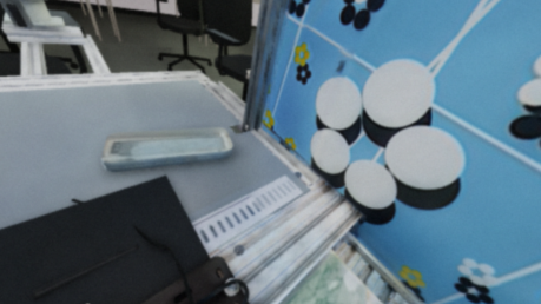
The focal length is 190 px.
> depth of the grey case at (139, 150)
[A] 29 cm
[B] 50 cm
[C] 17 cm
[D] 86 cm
[A]
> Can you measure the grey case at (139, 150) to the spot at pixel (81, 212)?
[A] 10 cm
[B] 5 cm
[A]
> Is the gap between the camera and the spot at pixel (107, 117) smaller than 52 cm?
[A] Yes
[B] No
[A]
